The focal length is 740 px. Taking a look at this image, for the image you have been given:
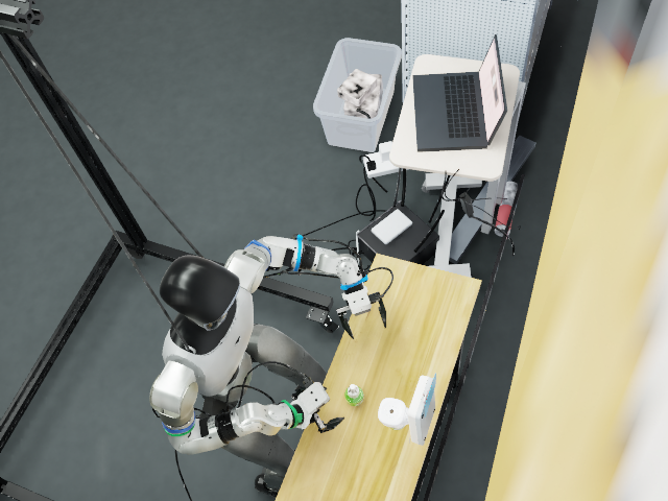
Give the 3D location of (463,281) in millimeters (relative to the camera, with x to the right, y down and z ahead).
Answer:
(343, 81, 1961)

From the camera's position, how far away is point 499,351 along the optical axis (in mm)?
2561

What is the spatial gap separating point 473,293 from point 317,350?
32.95 inches

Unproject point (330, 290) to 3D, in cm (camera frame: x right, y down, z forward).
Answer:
(-1.3, 14.8, 273.8)

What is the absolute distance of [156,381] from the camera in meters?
1.447

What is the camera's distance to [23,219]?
9.928 ft

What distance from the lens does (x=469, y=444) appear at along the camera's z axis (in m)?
2.410

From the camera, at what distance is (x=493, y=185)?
2468 mm

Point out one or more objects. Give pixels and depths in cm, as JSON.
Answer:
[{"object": "white mosquito repellent heater", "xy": [390, 420], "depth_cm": 152.1}, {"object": "translucent bin", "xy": [365, 61], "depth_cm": 309.8}]

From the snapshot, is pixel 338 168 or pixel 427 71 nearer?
pixel 427 71

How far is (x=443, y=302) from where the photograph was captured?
1936 mm

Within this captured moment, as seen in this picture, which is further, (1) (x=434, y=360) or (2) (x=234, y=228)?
(2) (x=234, y=228)

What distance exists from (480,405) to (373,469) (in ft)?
2.742

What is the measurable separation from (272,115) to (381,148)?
21.58 inches

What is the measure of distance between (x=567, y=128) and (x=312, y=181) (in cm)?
105.5

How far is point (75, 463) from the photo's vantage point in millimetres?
2493

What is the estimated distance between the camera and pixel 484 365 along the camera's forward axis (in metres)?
2.539

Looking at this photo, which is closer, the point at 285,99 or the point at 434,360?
the point at 434,360
